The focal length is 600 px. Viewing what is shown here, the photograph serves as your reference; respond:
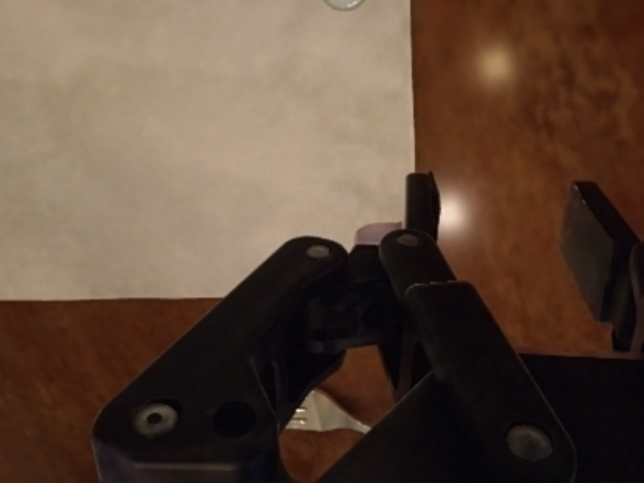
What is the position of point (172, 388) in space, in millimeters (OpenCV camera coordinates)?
(-20, 20, 89)

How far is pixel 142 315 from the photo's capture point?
28.1cm

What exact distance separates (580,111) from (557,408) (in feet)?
0.524

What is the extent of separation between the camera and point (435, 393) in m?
0.091

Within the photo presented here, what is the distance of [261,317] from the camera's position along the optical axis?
10.3 cm

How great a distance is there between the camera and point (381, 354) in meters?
0.131

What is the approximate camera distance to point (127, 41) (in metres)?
0.220

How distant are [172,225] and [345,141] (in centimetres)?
8.1

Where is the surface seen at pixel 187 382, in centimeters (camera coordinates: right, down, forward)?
(-1.8, 1.9, 9.0)

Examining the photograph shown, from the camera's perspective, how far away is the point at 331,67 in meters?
0.216

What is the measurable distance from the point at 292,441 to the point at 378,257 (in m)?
0.201

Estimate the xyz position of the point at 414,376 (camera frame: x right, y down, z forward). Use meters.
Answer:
(0.016, 0.023, 0.107)

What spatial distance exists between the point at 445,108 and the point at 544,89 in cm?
3.7

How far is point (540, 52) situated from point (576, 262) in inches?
3.61

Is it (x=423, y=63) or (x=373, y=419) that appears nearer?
(x=423, y=63)

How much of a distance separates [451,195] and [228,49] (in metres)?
0.102

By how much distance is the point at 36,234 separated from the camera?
0.264 m

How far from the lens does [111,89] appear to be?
230mm

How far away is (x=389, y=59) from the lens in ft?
0.693
